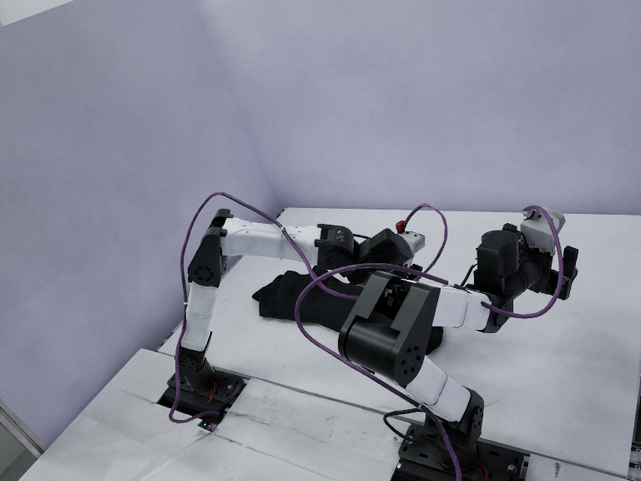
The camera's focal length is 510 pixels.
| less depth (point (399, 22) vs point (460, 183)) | Point (399, 22). |
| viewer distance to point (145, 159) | 1398 mm. |
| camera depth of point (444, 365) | 1061 mm. |
